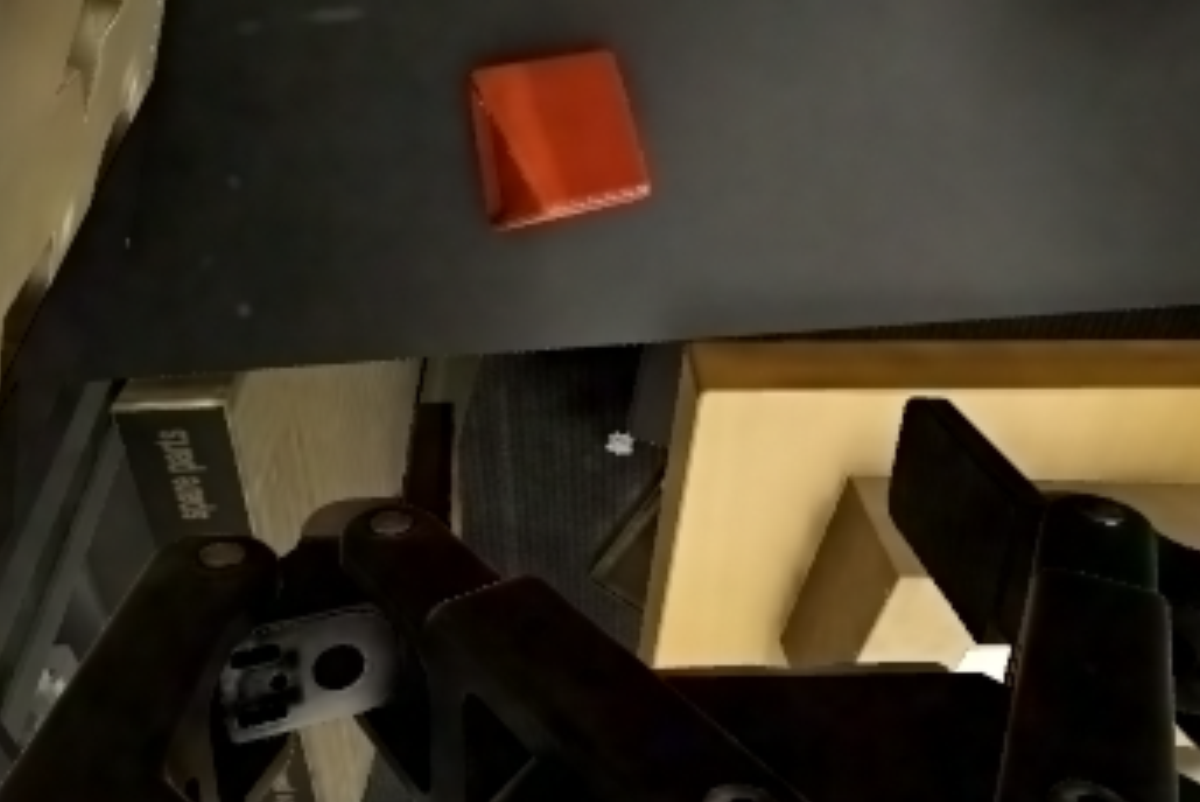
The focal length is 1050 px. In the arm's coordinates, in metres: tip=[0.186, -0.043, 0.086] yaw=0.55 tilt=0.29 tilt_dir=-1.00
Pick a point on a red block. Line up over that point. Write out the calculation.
Red block: at (561, 169)
Where the gripper would land: (600, 128)
Error right in the image ≈ -0.010 m
Error up in the image ≈ -0.007 m
Image right, in the arm's axes = (cos(yaw), sin(yaw)) = (cos(0.55), sin(0.55)) = (0.853, 0.523)
Image up, in the arm's axes = (-sin(yaw), cos(yaw)) = (-0.523, 0.853)
Move = error right · image right + error up · image up = -0.010 · (0.853, 0.523) + (-0.007) · (-0.523, 0.853) = (-0.005, -0.011) m
New position = tip + move = (0.186, -0.043) + (-0.005, -0.011) = (0.181, -0.054) m
Length of the move = √((-0.005)² + (-0.011)²) = 0.012 m
Lined up before the move (within 0.02 m)? 0.012 < 0.02, so yes
